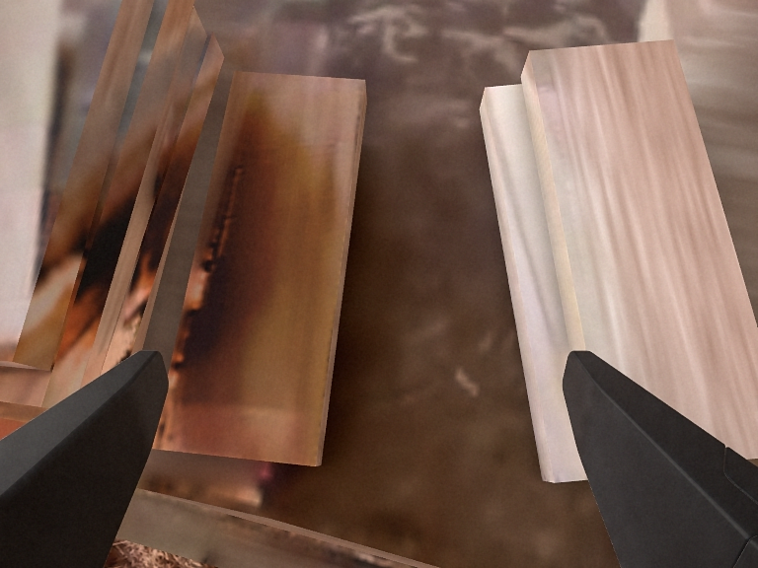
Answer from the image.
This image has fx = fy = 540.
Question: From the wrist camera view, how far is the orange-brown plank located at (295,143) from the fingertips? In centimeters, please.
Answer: Estimated at 18.9 cm.

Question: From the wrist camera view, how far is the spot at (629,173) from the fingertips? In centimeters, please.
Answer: Estimated at 18.8 cm.

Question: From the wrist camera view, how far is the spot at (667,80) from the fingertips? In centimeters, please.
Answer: Estimated at 23.4 cm.

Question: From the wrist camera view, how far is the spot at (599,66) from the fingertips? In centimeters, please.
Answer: Estimated at 22.3 cm.

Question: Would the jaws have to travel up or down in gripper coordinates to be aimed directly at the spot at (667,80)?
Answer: The gripper should go up.

